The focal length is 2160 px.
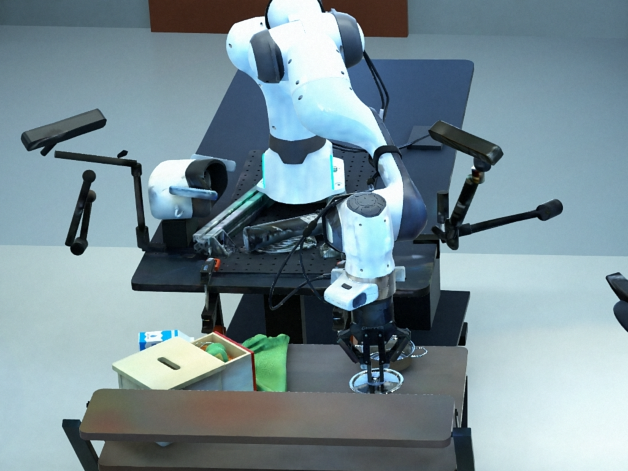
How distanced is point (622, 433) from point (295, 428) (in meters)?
1.744

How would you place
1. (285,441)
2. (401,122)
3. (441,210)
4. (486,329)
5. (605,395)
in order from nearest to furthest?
(285,441) → (441,210) → (401,122) → (605,395) → (486,329)

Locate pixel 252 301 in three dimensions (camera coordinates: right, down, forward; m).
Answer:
(-0.148, 0.158, 5.180)

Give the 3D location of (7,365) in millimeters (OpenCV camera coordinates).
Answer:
(-799, 338, 5638)

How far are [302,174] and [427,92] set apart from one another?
0.754 meters

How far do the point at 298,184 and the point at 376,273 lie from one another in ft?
2.392

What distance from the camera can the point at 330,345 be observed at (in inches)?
163.12

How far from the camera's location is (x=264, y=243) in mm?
4368

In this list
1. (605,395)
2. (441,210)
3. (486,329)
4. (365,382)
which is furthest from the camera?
(486,329)

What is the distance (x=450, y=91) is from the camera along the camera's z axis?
5.121 metres

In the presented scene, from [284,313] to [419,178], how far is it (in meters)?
0.511

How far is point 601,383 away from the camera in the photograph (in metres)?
5.411

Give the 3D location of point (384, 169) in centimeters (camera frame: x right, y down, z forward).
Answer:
(12.7, -11.9, 389.2)

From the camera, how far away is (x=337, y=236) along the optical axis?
3804mm

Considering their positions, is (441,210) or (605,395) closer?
(441,210)

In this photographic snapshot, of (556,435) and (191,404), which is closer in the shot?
(191,404)

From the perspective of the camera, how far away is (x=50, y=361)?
5.646 meters

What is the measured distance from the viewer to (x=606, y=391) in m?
5.373

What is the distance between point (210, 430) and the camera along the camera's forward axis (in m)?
3.638

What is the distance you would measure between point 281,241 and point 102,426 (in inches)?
32.91

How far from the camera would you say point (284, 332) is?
4.391m

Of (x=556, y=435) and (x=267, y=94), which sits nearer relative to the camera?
(x=267, y=94)

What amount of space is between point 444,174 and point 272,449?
3.558ft
